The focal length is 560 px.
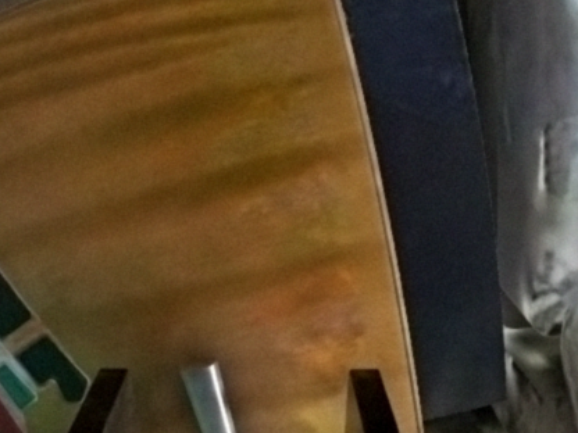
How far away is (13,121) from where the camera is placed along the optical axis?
0.404ft

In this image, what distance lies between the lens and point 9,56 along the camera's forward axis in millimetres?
119

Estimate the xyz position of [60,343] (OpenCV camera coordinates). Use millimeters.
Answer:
(-61, 33, 138)

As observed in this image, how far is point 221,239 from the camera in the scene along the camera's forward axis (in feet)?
0.431

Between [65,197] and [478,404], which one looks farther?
[478,404]

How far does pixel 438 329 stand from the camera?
2.370ft

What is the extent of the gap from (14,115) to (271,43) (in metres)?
0.063

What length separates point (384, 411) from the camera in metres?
0.106

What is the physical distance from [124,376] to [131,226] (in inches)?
1.40

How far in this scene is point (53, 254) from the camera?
0.433 feet

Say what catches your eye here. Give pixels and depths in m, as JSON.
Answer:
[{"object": "silver spoon", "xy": [211, 418], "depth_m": 0.135}]

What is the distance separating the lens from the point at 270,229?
0.429ft

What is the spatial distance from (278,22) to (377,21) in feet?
1.799

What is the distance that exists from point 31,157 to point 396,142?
22.52 inches

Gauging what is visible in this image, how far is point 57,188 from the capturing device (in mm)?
128

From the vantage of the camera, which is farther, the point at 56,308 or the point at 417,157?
the point at 417,157

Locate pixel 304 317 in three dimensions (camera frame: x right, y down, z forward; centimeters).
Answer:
(0.4, 2.5, 13.6)
